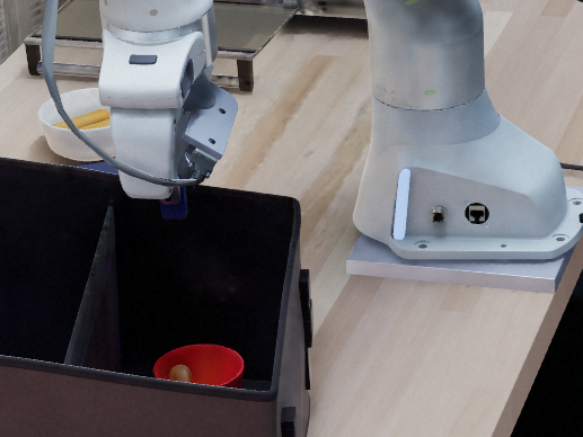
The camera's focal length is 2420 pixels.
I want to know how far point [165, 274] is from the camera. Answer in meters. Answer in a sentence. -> That's 2.13 m.
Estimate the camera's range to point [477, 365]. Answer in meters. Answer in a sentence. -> I'd estimate 2.19 m.
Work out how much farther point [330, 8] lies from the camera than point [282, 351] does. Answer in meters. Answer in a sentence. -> It's 1.03 m farther away.
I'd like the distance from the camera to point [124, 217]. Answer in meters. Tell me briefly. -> Roughly 2.11 m from the viewpoint.
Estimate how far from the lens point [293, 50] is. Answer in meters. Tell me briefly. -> Depth: 2.87 m.
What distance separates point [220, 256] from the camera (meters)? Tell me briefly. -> Roughly 2.11 m from the viewpoint.
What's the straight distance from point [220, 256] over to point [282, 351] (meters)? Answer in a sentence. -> It comes to 0.28 m.
